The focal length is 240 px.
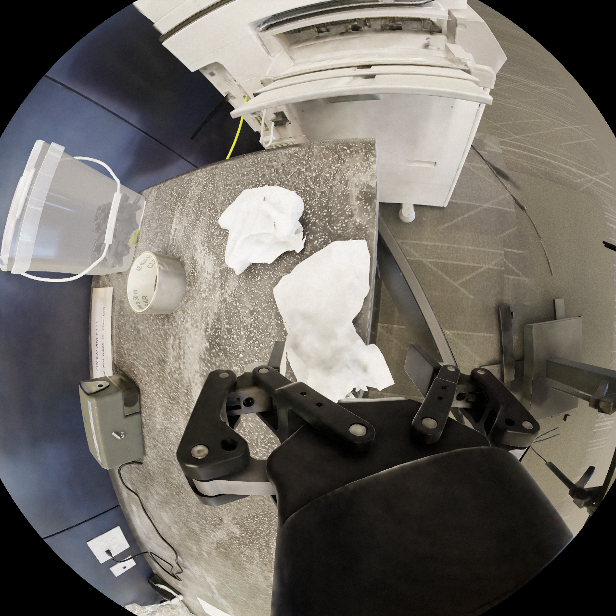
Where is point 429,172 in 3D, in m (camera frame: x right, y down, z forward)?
(0.428, -0.479, 0.687)

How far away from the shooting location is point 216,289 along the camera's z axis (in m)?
0.283

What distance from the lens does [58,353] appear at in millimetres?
341

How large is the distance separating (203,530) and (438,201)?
131.1cm

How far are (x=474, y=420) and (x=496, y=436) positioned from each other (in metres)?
0.036

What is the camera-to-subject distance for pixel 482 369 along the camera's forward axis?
0.361 feet

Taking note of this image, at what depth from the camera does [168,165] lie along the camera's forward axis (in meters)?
0.584

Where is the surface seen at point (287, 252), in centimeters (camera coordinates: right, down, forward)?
(-2.2, -5.9, 25.4)

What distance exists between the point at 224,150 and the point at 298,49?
57.6 cm

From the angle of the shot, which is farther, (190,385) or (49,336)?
(49,336)

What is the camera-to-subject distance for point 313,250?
0.244m

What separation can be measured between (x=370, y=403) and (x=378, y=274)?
886mm

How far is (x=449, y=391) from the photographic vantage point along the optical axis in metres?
0.087

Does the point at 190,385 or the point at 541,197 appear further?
the point at 541,197

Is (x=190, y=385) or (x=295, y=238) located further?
(x=190, y=385)

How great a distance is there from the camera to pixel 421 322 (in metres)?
0.422

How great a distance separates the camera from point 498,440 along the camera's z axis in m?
0.066
